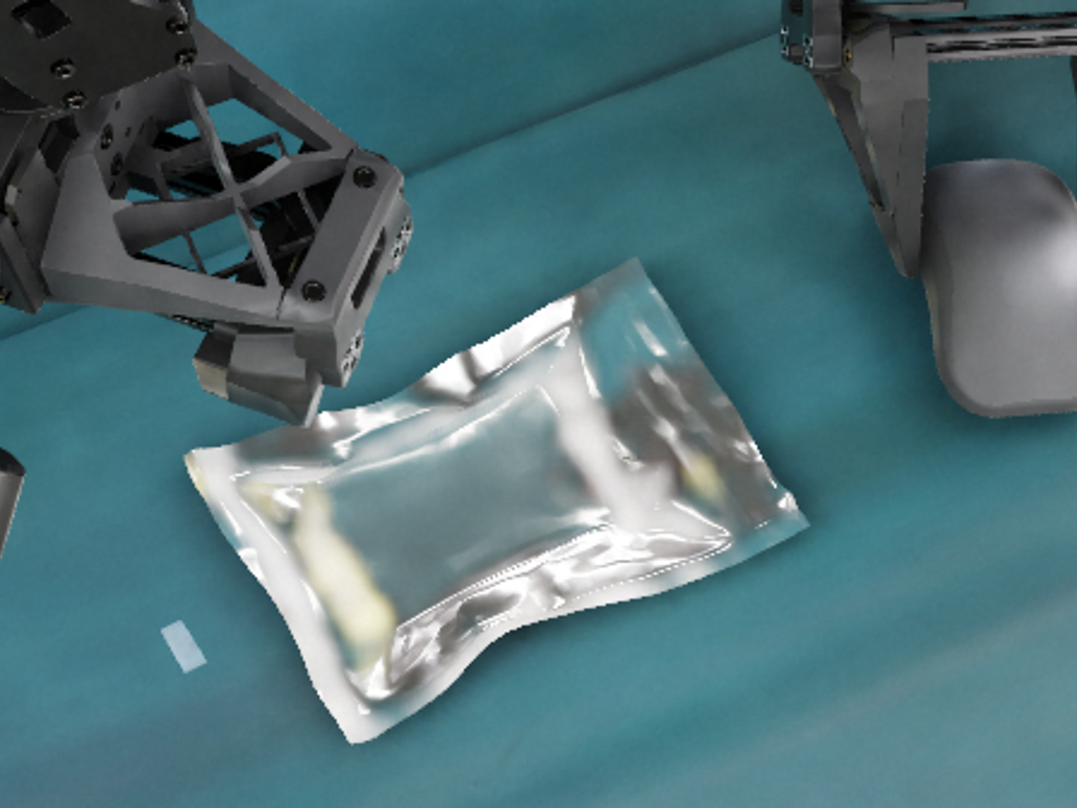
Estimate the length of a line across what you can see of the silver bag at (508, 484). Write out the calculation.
True size ≈ 17.1 cm
Opposite edges: (272, 598), (718, 385)
Apparent size = sqrt((718 - 272)^2 + (598 - 385)^2) = 494 px
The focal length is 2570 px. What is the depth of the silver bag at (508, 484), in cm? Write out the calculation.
Distance = focal length * true size / apparent size = 2570 * 17.1 / 494 = 89.0 cm
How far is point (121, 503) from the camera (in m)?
0.864
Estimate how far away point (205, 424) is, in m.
0.882
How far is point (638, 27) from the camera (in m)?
0.986
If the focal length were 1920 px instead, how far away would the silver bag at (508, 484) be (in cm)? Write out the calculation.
Distance = focal length * true size / apparent size = 1920 * 17.1 / 494 = 66.5 cm
